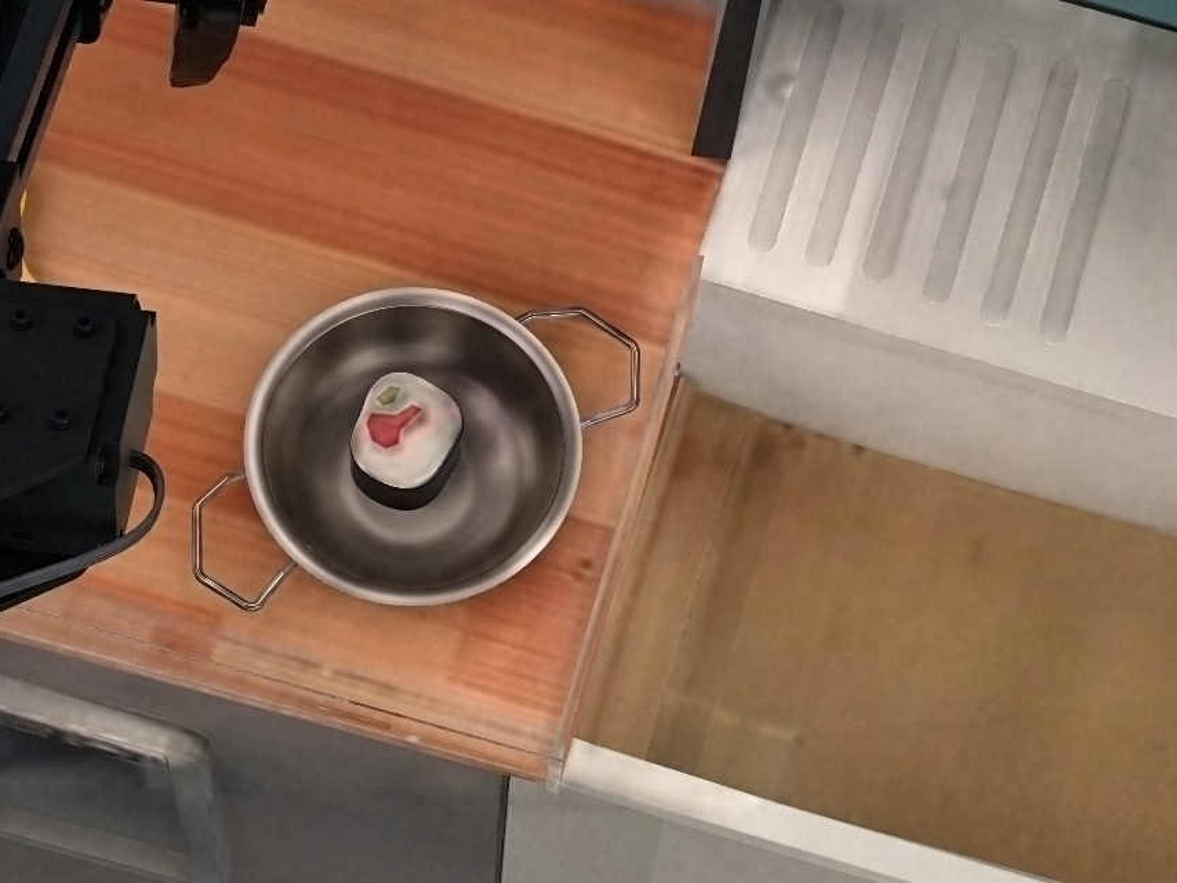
* **gripper opening for the sushi:** 0.03 m
